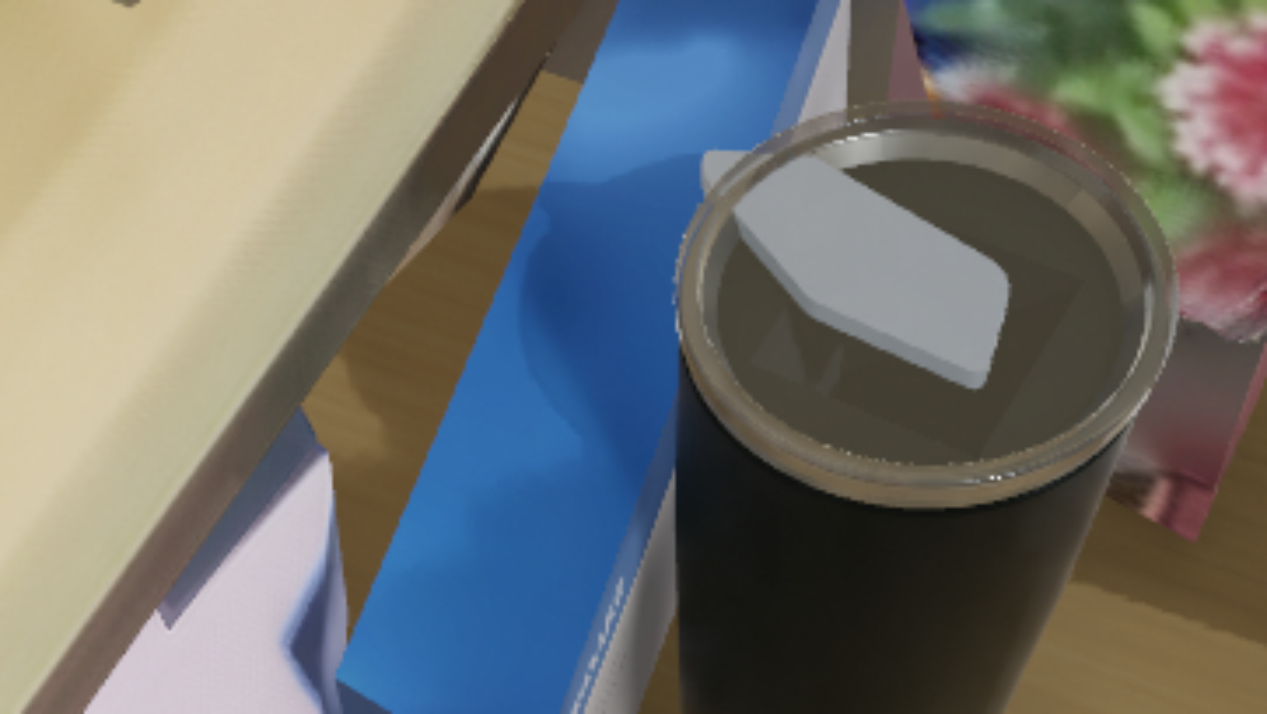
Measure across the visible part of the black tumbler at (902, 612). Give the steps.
Actual span ≈ 7.7 cm
Edges: (675, 578), (1042, 634)
Span in the image = √((1042 − 675)² + (634 − 578)²) = 371 px
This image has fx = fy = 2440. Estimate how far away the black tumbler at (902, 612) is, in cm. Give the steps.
Distance = focal length × actual span ÷ span in the image = 2440 × 7.7 ÷ 371 = 50.6 cm
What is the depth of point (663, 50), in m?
0.592
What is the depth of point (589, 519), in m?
0.519
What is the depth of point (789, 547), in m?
0.472
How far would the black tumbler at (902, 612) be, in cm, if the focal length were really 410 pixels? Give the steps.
Distance = focal length × actual span ÷ span in the image = 410 × 7.7 ÷ 371 = 8.5 cm
